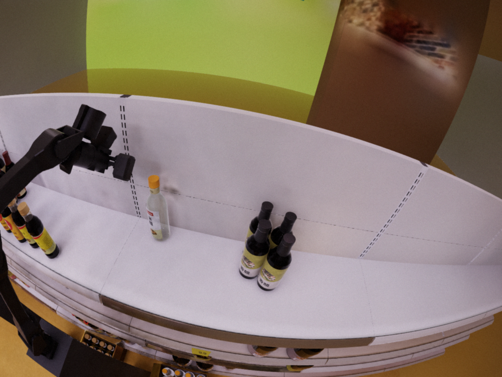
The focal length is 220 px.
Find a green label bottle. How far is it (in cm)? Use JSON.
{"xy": [273, 274], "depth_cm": 58.8}
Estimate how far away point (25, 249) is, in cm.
51.8
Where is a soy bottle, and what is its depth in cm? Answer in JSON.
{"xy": [32, 220], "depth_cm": 44.5}
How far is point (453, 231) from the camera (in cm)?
68.7
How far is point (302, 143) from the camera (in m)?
0.545
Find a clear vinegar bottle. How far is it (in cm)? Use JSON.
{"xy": [160, 214], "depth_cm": 64.9}
